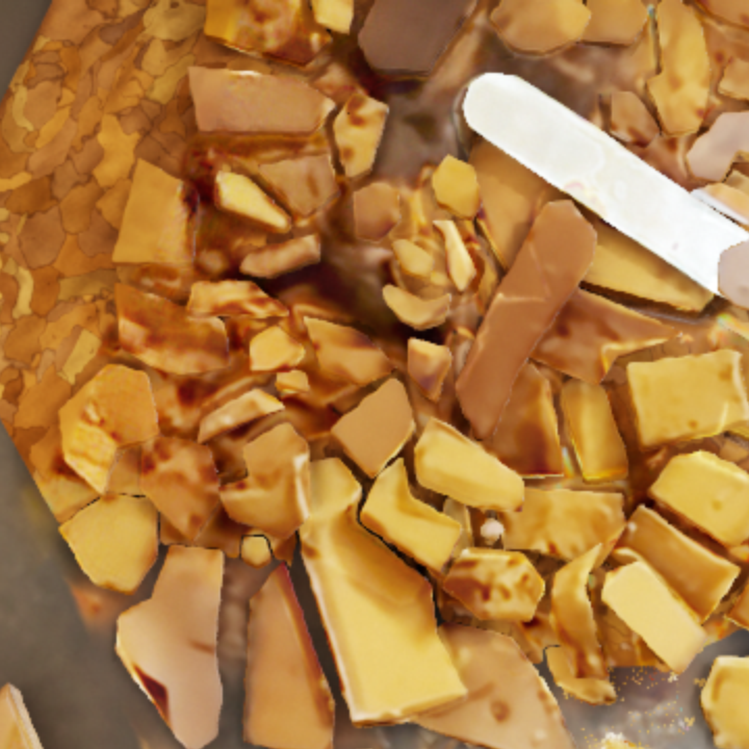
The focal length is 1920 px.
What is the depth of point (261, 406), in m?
0.88
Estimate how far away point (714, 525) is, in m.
0.87
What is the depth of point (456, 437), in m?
0.85
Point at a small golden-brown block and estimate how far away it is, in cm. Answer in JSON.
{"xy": [712, 508], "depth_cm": 86.7}
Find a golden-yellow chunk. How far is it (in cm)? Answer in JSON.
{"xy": [477, 571], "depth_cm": 87.1}
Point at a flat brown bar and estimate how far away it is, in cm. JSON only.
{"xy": [562, 269], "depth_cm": 86.8}
